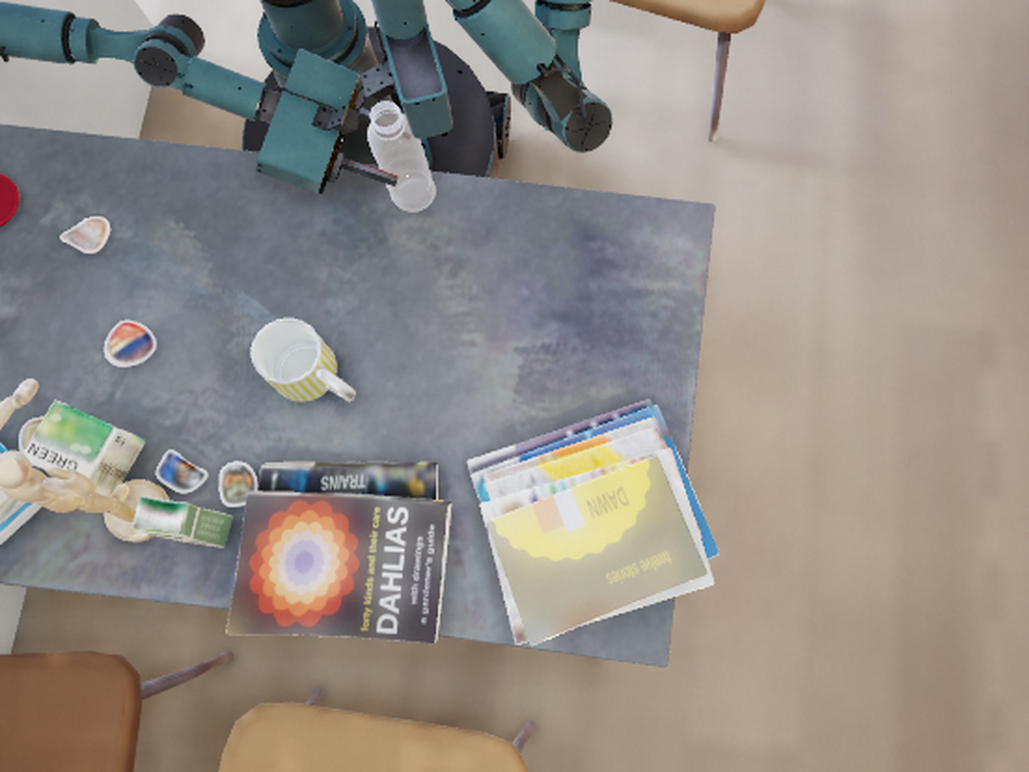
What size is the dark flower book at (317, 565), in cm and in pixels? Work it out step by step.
True span ~ 23.5 cm
Edge pixels: (236, 562), (445, 570)
Span in the image = sqrt((445 - 236)**2 + (570 - 562)**2) = 209 px
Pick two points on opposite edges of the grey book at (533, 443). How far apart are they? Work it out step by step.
True span ~ 23.5 cm
Edge pixels: (468, 468), (650, 399)
Span in the image = sqrt((650 - 468)**2 + (468 - 399)**2) = 195 px
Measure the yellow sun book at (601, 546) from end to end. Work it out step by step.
True span ~ 20.1 cm
Edge pixels: (509, 583), (681, 514)
Span in the image = sqrt((681 - 509)**2 + (583 - 514)**2) = 185 px
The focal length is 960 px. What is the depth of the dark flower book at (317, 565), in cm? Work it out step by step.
Depth = focal length * true span / span in the image = 960 * 23.5 / 209 = 107.9 cm
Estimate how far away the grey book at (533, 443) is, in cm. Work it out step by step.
Depth = focal length * true span / span in the image = 960 * 23.5 / 195 = 115.7 cm
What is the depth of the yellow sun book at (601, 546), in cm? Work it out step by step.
Depth = focal length * true span / span in the image = 960 * 20.1 / 185 = 104.3 cm
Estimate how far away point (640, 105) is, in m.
2.170
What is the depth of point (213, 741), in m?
1.761
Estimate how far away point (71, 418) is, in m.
1.097
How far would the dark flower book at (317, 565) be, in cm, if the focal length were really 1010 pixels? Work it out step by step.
Depth = focal length * true span / span in the image = 1010 * 23.5 / 209 = 113.6 cm
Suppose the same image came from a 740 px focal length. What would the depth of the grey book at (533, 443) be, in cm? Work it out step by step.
Depth = focal length * true span / span in the image = 740 * 23.5 / 195 = 89.2 cm
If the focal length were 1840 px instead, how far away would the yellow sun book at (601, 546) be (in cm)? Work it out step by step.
Depth = focal length * true span / span in the image = 1840 * 20.1 / 185 = 199.9 cm
